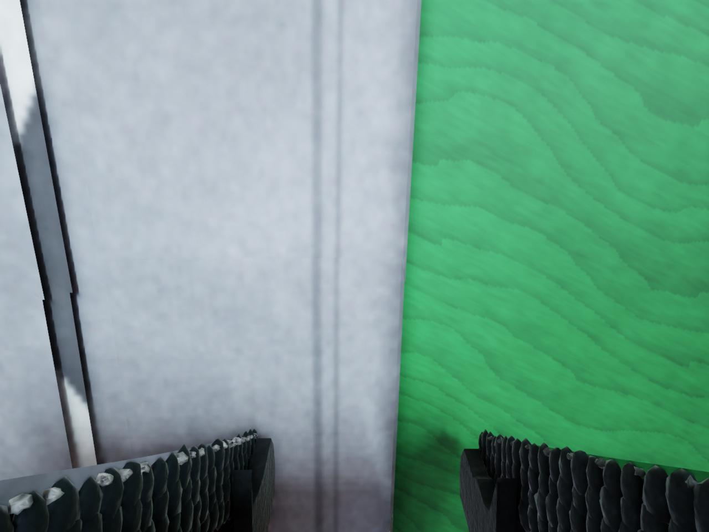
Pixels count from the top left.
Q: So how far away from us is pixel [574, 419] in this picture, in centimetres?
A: 9.8
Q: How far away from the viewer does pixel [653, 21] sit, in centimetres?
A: 7.6
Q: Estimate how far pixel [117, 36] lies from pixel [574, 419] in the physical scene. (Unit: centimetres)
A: 12.4
